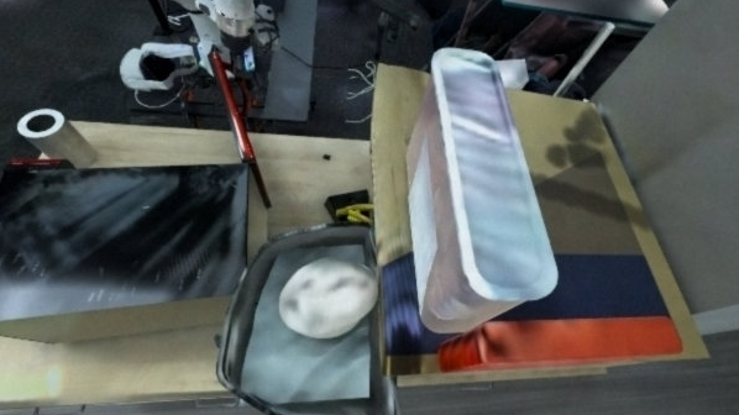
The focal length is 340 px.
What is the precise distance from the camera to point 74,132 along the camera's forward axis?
1040 mm

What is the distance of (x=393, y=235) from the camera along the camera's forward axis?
2.324ft

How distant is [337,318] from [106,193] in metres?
0.561

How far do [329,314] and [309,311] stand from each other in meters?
0.038

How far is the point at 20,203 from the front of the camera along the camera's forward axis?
2.419ft

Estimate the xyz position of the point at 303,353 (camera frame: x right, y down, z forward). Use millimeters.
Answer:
(-124, 284, 664)

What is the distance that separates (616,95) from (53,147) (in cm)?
160.0

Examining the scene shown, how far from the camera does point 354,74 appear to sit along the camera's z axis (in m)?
2.705

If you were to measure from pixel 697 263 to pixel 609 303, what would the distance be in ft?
0.786

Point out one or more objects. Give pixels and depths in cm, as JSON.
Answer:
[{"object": "red slab", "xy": [599, 346], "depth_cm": 40.4}, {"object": "white equipment", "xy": [136, 67], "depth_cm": 119.9}, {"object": "microwave", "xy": [37, 224], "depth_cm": 72.0}, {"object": "cylinder", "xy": [56, 129], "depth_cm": 98.7}]

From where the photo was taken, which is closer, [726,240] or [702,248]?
[726,240]

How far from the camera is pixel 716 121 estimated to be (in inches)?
26.74

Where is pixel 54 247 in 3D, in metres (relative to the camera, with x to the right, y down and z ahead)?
(-0.597, 0.078, 0.702)

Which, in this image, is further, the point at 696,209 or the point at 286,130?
the point at 286,130

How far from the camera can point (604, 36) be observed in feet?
2.919

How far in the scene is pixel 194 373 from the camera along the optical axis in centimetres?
85.8

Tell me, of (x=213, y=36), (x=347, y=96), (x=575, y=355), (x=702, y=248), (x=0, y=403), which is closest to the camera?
(x=575, y=355)

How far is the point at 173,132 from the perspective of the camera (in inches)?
47.44
